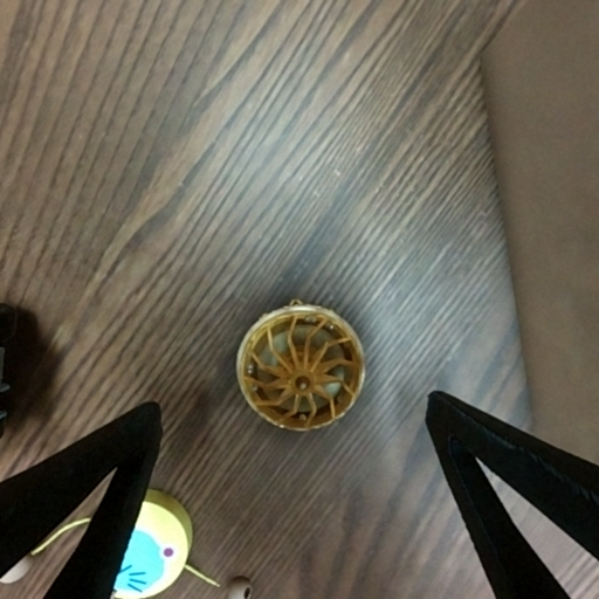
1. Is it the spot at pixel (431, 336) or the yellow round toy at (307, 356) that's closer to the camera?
yellow round toy at (307, 356)
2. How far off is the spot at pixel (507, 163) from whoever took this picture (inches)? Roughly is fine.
5
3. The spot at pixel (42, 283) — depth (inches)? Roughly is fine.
5
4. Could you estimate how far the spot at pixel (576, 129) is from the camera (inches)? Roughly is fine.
3
